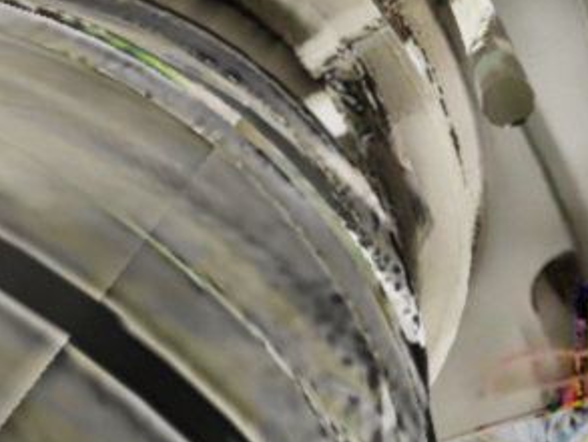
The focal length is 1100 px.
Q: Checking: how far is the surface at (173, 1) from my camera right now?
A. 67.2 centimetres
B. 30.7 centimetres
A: B
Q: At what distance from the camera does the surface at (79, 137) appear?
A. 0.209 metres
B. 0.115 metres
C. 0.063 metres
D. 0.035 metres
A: B
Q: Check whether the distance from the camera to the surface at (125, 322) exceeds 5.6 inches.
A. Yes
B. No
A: B
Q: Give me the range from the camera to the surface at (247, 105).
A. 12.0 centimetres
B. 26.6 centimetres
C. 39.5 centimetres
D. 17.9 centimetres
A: D
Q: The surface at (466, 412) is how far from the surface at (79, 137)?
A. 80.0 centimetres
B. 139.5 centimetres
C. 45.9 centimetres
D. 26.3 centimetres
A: D
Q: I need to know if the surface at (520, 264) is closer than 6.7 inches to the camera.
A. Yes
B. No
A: B
